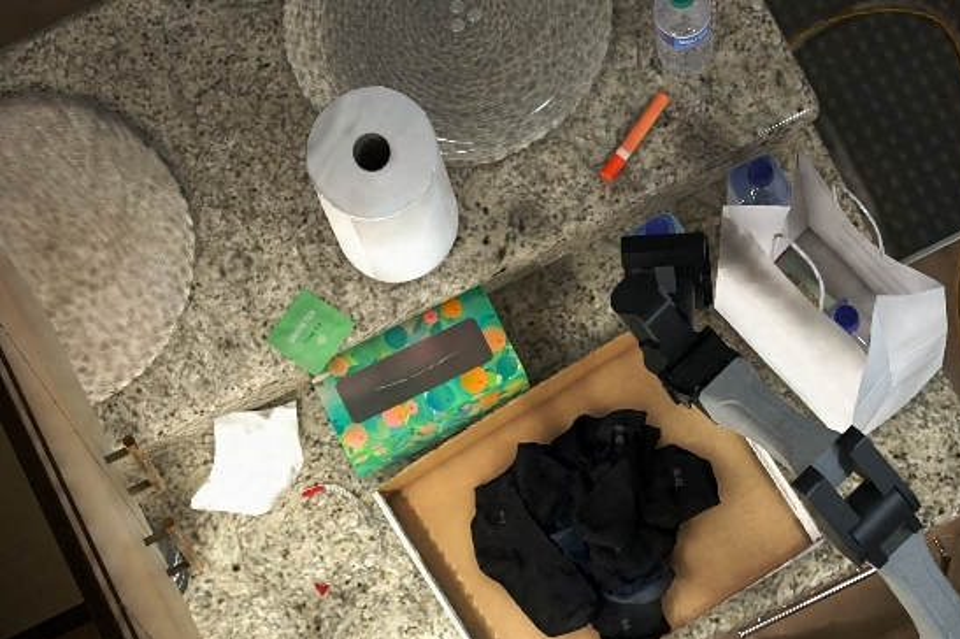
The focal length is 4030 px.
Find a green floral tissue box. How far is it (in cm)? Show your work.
Position in the image: (439, 388)
Opposite edges: (333, 425), (506, 338)
Apparent size = sqrt((506 - 333)^2 + (425 - 338)^2) = 194 px
Real size: about 21.9 cm
Depth = focal length * real size / apparent size = 4030 * 21.9 / 194 = 454.9 cm
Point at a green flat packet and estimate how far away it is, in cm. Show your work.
Position in the image: (295, 339)
Opposite edges: (291, 359), (328, 305)
Apparent size = sqrt((328 - 291)^2 + (359 - 305)^2) = 65 px
Real size: about 7.5 cm
Depth = focal length * real size / apparent size = 4030 * 7.5 / 65 = 465.0 cm
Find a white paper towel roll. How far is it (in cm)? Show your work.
Position in the image: (392, 155)
Opposite edges: (321, 204), (443, 163)
Apparent size = sqrt((443 - 321)^2 + (204 - 163)^2) = 129 px
Real size: about 14.0 cm
Depth = focal length * real size / apparent size = 4030 * 14.0 / 129 = 437.4 cm
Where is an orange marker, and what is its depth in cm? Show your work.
Position in the image: (657, 102)
Opposite edges: (621, 156), (665, 94)
Apparent size = sqrt((665 - 621)^2 + (156 - 94)^2) = 76 px
Real size: about 8.8 cm
Depth = focal length * real size / apparent size = 4030 * 8.8 / 76 = 466.6 cm
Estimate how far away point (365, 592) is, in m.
4.611
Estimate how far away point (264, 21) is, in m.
4.656
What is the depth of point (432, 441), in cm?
464.0
